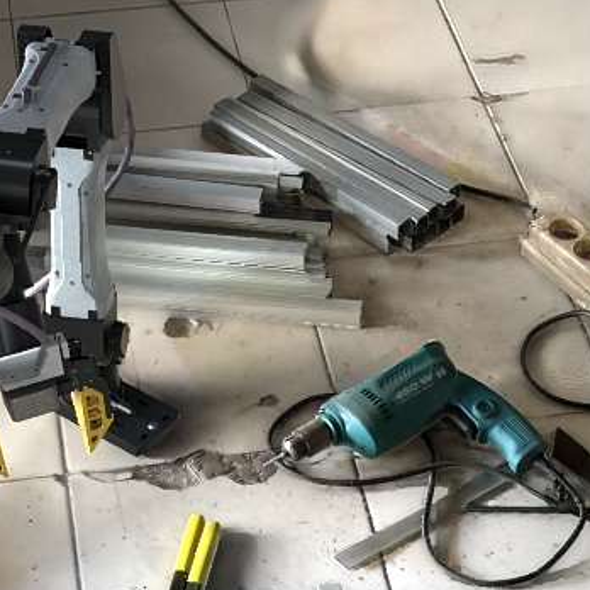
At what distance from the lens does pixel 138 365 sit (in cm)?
218.0

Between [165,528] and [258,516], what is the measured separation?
96 millimetres

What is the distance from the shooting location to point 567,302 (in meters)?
2.268

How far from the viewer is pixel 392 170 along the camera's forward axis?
2.387m

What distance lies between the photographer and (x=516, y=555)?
6.453ft

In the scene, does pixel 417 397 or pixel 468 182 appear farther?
pixel 468 182

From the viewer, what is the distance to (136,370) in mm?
2173

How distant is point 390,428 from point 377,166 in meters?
0.464

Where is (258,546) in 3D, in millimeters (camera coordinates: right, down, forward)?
(-37, 254, 1973)

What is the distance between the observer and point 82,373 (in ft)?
5.463

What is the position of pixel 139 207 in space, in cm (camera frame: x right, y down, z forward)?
(-18.6, -10.5, 233.1)

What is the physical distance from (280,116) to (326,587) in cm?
77.1

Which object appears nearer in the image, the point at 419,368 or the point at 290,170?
the point at 419,368

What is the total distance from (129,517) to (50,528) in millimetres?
82

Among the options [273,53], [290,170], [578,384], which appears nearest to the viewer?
[578,384]

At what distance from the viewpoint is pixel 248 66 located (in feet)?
8.675

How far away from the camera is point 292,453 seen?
2.022 meters
